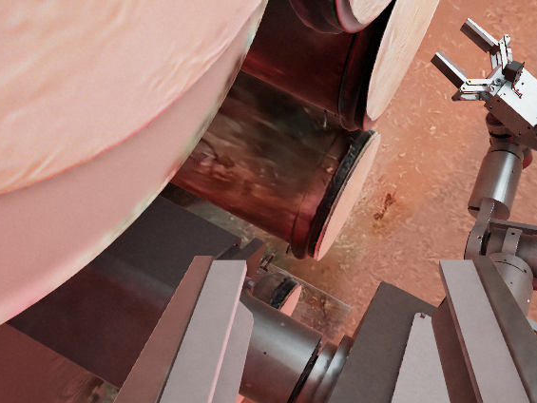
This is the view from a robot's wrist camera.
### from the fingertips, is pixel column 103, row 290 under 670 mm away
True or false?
True.

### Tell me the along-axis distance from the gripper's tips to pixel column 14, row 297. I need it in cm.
8 cm.

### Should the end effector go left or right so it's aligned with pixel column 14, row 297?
Left.

